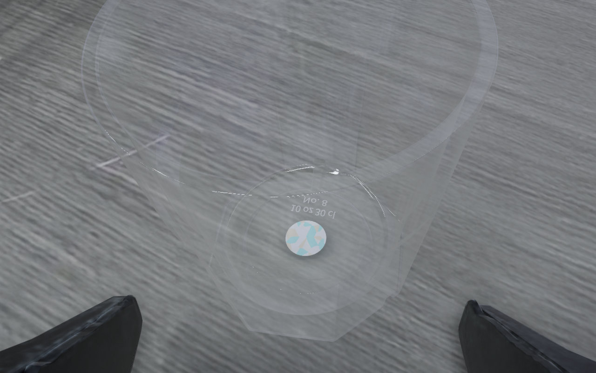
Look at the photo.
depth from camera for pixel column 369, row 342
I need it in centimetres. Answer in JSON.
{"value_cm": 17}
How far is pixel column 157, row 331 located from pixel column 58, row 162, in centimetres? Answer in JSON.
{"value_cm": 8}
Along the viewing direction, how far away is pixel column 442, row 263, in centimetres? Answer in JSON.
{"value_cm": 18}
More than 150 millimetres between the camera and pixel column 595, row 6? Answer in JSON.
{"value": true}
